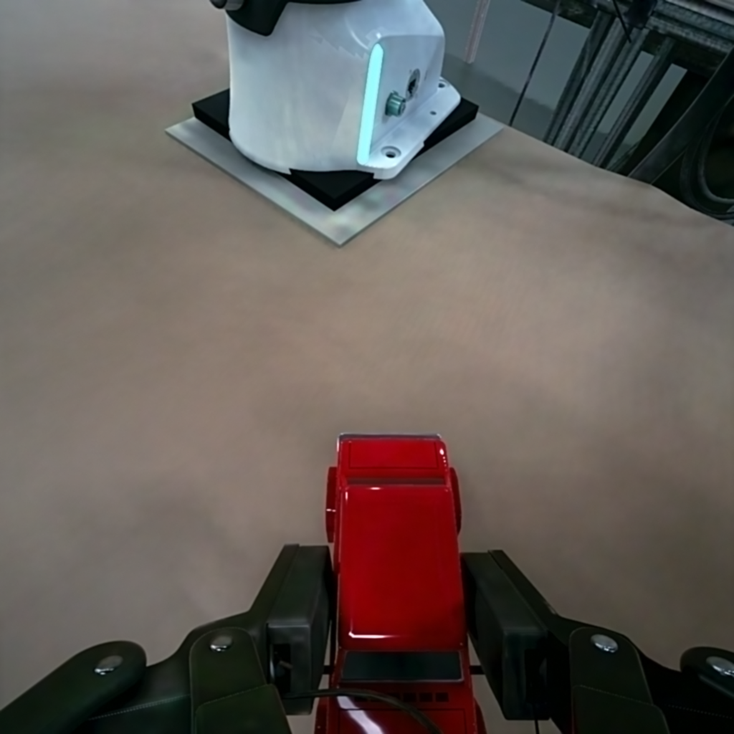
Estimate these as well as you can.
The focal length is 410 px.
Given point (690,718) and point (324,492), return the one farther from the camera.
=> point (324,492)
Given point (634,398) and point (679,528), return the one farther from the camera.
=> point (634,398)
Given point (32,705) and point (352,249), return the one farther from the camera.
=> point (352,249)
